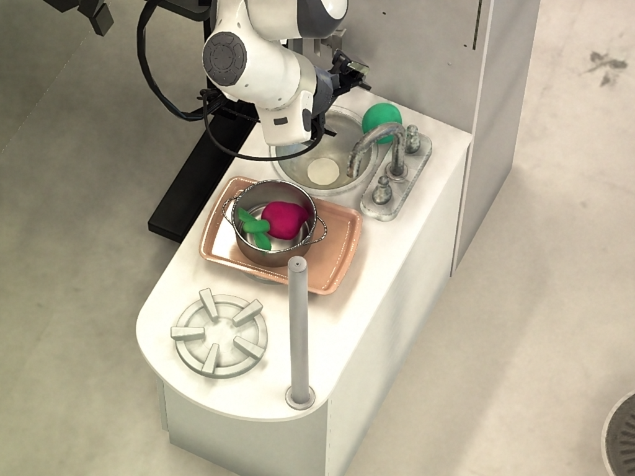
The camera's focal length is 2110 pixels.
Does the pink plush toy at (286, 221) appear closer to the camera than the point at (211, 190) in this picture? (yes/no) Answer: yes
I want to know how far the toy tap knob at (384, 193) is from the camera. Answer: around 3.09 m
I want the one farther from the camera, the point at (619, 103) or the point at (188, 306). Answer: the point at (619, 103)
